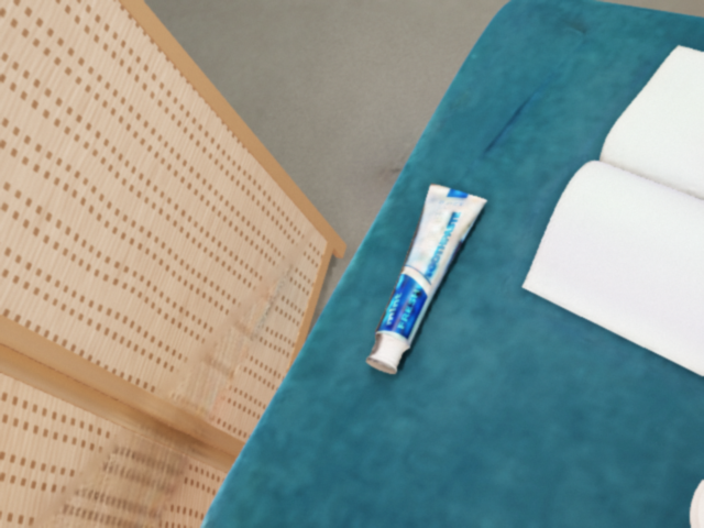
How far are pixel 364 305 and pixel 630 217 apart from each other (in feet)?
0.862

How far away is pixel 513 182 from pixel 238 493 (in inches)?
15.76

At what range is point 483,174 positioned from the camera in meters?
0.851

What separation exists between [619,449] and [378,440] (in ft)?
0.688

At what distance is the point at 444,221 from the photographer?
0.824 metres

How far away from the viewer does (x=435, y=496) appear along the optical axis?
0.730 metres

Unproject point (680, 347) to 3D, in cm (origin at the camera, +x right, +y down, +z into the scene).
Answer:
(27.3, 6.9, 70.5)

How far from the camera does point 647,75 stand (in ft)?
2.728

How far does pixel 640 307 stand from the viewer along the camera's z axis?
28.64 inches

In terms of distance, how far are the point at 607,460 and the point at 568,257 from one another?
0.183 meters

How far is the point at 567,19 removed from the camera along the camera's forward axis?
0.896 meters

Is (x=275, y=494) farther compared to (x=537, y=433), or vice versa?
(x=275, y=494)

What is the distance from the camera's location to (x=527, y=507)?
27.50 inches

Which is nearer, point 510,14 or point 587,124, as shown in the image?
point 587,124

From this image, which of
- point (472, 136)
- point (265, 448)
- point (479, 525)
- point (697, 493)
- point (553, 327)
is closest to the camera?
point (697, 493)

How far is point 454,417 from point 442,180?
248 mm

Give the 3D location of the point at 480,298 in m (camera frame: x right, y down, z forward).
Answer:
(0.120, 0.032, 0.794)

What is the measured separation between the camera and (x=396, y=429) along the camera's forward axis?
76.9 cm

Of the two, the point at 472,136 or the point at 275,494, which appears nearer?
the point at 275,494

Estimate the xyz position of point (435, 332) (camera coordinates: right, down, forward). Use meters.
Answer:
(0.078, 0.065, 0.796)

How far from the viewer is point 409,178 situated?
34.71 inches

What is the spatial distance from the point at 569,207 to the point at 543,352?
0.449ft

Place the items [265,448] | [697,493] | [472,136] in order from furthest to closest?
[472,136] → [265,448] → [697,493]
